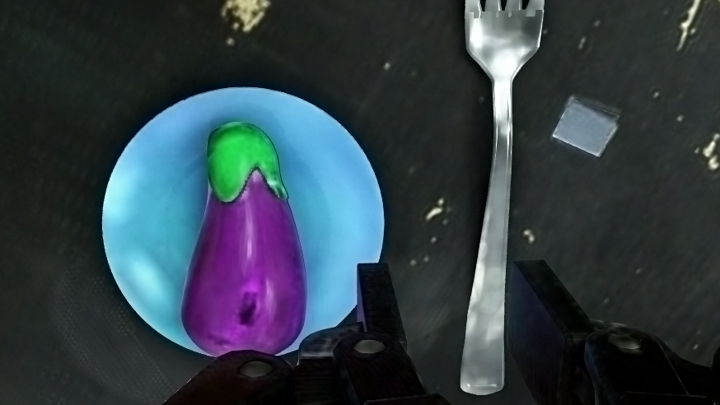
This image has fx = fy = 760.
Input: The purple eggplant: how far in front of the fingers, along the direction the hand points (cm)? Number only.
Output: 6.3
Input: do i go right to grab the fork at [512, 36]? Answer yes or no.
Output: Yes.
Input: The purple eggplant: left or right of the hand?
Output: left
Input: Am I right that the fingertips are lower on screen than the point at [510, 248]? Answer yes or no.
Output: Yes.
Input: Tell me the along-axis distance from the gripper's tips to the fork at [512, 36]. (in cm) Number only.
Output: 10.5
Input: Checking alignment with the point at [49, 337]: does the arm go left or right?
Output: left
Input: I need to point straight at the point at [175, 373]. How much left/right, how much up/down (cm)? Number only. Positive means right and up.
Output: (-8.4, -7.9)
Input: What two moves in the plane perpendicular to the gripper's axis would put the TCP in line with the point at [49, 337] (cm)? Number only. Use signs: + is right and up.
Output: (-13.1, -6.3)
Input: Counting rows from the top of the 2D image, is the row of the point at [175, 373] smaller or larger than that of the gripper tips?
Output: Larger.
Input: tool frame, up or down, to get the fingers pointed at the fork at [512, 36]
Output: up
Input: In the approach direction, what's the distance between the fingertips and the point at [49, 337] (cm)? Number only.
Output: 10.5
